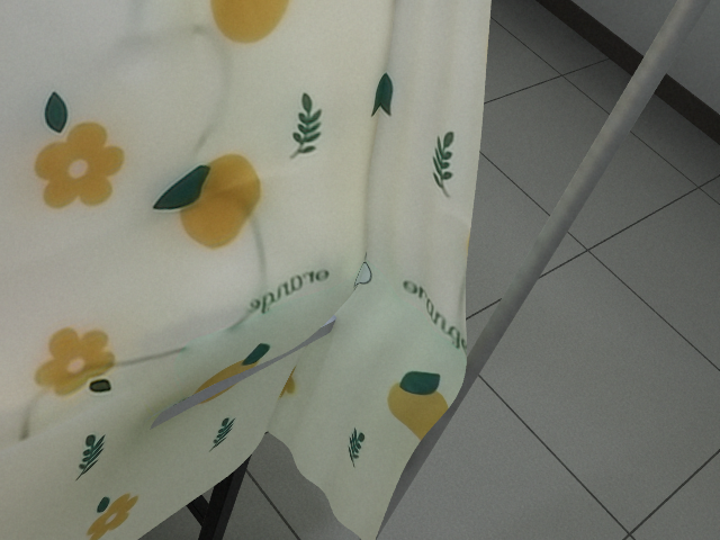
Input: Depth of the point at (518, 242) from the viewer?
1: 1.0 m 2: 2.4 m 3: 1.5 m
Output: 2
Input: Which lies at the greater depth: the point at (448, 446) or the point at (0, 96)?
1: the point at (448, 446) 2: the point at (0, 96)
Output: 1
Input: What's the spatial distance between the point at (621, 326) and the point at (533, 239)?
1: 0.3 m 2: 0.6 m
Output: 1
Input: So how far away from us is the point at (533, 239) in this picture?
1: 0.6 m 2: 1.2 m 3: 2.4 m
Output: 3
